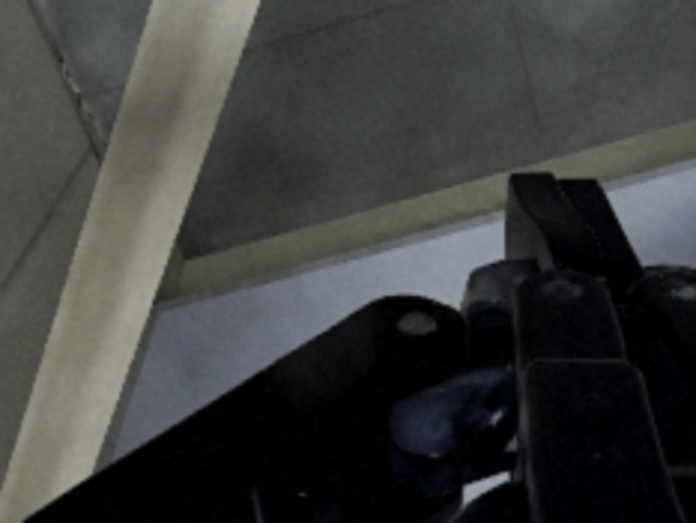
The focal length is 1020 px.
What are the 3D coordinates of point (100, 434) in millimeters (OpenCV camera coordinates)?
(-52, 36, 215)

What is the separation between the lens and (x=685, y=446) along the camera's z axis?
109mm

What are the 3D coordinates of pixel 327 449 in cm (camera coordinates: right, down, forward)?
(-0.2, 1.9, 10.3)

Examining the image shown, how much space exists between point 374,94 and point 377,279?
0.208m

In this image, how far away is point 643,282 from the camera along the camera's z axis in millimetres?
124

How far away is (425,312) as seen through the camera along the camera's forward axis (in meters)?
0.120

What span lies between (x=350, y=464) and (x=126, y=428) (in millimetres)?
640

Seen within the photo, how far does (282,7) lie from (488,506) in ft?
2.876

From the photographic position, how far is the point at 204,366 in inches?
35.12

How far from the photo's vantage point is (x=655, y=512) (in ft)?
0.264

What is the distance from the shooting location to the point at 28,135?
0.753 meters

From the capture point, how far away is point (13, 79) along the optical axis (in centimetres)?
75.4

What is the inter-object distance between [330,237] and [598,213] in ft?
2.777

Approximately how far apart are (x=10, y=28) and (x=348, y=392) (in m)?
0.741

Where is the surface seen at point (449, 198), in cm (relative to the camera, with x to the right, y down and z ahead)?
(9.8, -6.1, 98.9)

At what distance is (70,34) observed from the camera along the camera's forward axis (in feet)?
3.087

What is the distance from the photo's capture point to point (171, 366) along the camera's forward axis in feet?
2.828
